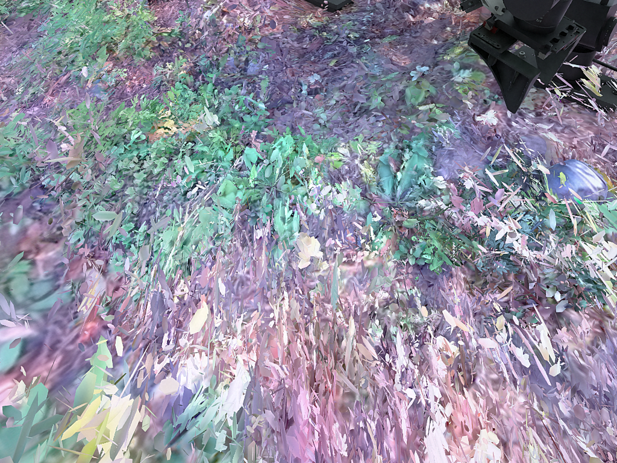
the spot at pixel (x=220, y=14) farther than the small weed at (x=395, y=224) by: 15.1 inches
the green weed at (x=438, y=237) farther than the spot at pixel (x=444, y=424) by: 5.9 inches
the spot at pixel (x=174, y=35) farther than the spot at pixel (x=614, y=236) by: 16.9 inches
the spot at pixel (x=13, y=107) farther than the spot at pixel (x=474, y=163) by: 5.4 inches
the spot at pixel (x=13, y=107) / the green weed at (x=438, y=237) distance: 31.7 inches
camera-to-spot at pixel (x=110, y=260) distance: 28.3 inches
distance from the small weed at (x=395, y=224) to the spot at pixel (x=110, y=260): 16.1 inches
dist the spot at pixel (x=614, y=236) to the spot at pixel (x=220, y=14): 34.3 inches
